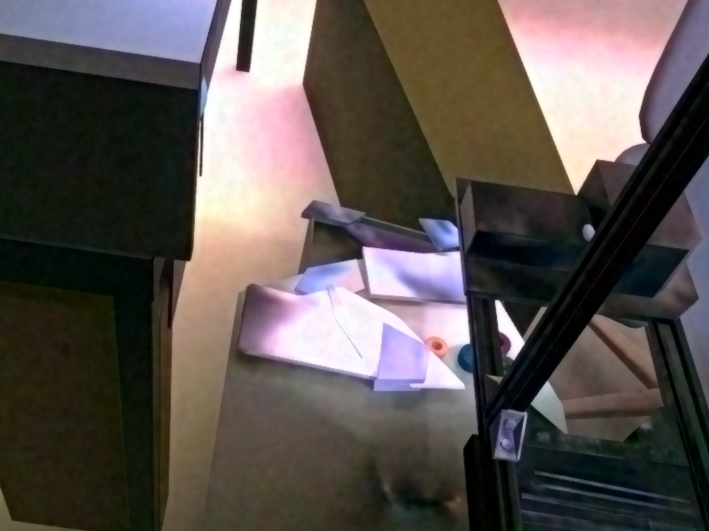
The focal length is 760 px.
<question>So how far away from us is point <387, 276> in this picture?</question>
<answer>Point <387, 276> has a depth from the camera of 1012 mm.</answer>
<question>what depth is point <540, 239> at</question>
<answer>The camera sees point <540, 239> at a depth of 706 mm.</answer>
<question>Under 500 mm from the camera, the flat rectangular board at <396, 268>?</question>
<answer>No</answer>
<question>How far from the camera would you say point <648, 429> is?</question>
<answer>The distance from the camera to point <648, 429> is 659 mm.</answer>
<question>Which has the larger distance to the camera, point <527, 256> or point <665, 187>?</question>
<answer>Looking at point <527, 256> and point <665, 187>, the one further back is point <527, 256>.</answer>
